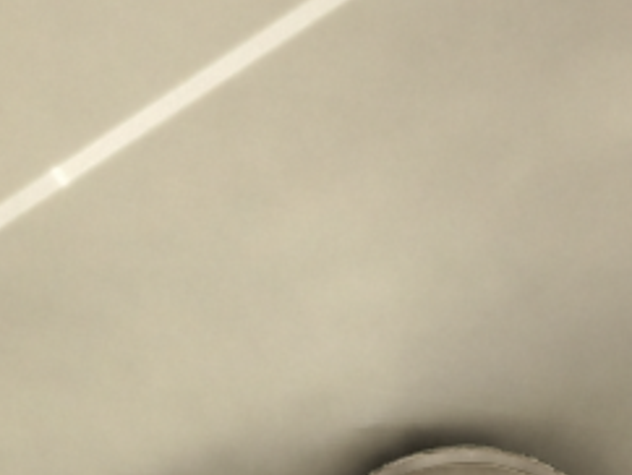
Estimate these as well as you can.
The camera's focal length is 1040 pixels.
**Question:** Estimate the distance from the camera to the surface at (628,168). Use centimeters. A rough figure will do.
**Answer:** 15

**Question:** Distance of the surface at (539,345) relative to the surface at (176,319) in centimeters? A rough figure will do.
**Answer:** 6

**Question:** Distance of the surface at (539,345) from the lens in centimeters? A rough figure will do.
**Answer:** 16

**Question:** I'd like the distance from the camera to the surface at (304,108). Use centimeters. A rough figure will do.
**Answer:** 15

